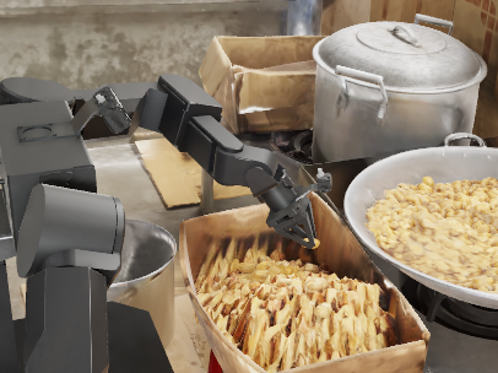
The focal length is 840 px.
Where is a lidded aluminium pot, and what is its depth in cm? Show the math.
Location: (421, 69)
Endpoints: (317, 49), (479, 61)
Size in the image = sqrt((479 - 317)^2 + (61 - 49)^2) = 162 px
Physical size ≈ 38.7 cm
Distance = focal length * physical size / size in the image = 840 * 38.7 / 162 = 200.7 cm
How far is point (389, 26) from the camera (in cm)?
209.3
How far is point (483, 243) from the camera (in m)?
1.63
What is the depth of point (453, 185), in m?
1.86
